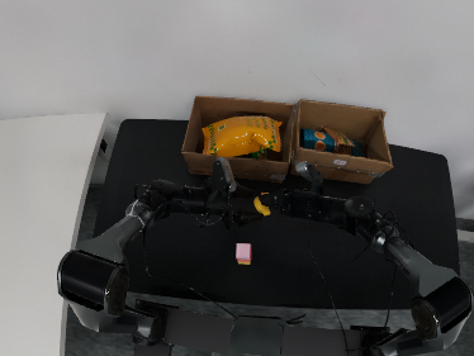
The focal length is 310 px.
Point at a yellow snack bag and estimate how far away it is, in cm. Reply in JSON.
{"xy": [254, 138], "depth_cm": 79.1}
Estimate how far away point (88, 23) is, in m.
0.56
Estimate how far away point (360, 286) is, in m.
0.92
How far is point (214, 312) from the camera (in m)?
1.57
